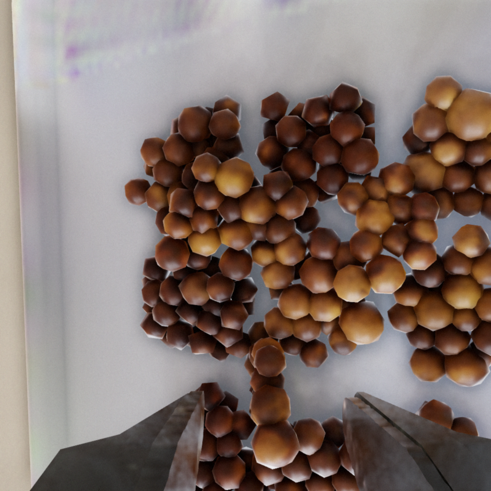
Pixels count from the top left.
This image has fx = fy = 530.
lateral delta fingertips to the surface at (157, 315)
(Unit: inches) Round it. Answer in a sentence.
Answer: The left-right offset of the surface at (157, 315) with respect to the end effector is 1 in to the left.
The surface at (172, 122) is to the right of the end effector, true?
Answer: No.
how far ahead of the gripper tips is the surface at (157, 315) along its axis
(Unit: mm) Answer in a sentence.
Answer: The along-axis distance from the fingertips to the surface at (157, 315) works out to 24 mm.
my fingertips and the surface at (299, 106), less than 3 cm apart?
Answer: No.
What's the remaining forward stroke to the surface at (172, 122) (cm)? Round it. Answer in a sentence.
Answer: Along the tool axis, the surface at (172, 122) sits beyond the tool tip by 3 cm.
